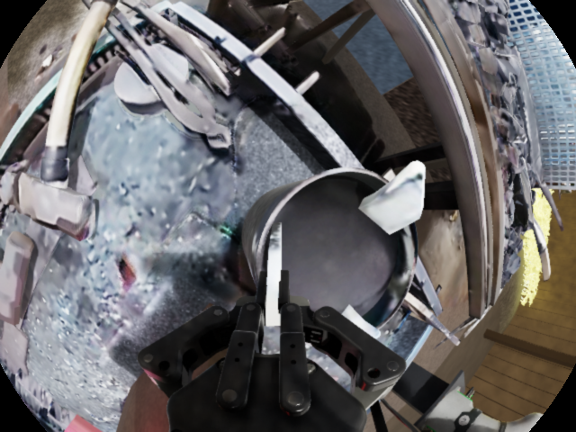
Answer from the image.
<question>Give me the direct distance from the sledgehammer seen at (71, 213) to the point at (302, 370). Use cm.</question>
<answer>about 34.4 centimetres</answer>
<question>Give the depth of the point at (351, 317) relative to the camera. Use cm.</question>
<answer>about 24.2 centimetres</answer>
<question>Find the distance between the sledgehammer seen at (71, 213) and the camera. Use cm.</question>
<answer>about 20.9 centimetres</answer>
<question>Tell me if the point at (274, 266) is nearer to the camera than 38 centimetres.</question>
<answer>yes</answer>
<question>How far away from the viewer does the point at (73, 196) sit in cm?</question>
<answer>about 21.3 centimetres</answer>
